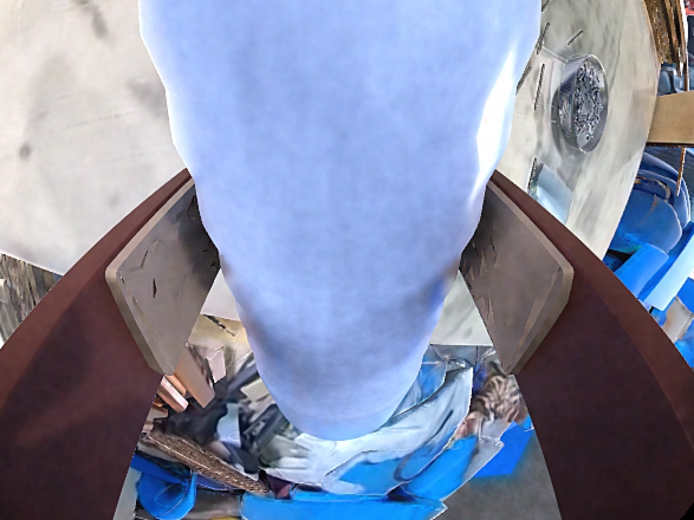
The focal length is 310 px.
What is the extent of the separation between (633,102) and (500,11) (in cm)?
68.1

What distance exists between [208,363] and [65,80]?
926 millimetres

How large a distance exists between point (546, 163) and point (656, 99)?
613 mm

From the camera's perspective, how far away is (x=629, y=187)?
1.582 ft

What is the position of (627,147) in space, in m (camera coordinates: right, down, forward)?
(0.542, -0.195, 0.403)

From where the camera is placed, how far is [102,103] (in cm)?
11.7

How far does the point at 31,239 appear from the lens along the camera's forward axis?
0.127m

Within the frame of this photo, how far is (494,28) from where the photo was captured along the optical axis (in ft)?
0.058

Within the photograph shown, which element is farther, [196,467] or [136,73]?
[196,467]

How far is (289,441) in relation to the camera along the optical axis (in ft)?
3.628

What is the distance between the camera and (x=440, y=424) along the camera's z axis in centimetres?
116.9

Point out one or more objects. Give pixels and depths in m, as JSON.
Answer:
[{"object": "plywood board", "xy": [665, 123], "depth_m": 0.401}]

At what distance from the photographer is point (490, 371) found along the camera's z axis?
1.539m

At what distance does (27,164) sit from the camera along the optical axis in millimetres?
108

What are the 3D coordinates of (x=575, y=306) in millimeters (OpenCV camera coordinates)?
(29, 7, 32)

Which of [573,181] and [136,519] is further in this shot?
[136,519]

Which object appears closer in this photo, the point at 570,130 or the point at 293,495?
the point at 570,130

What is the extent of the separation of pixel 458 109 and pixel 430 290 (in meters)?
0.031
